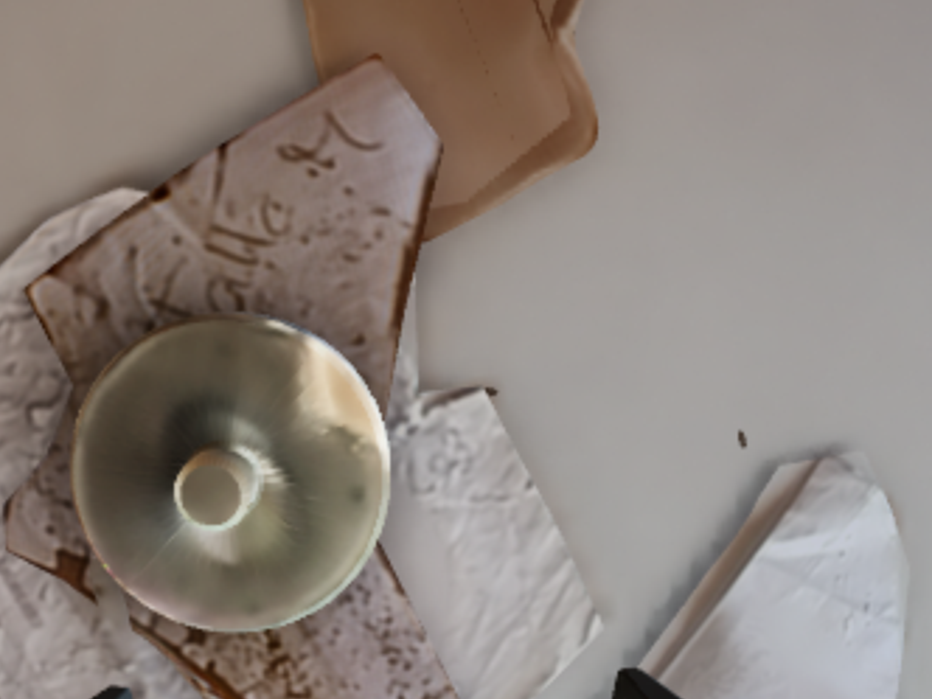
Question: Would a 3 cm slot accommodate the metal weight at [245, 534] widthwise? Answer in JSON.
Answer: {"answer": false}

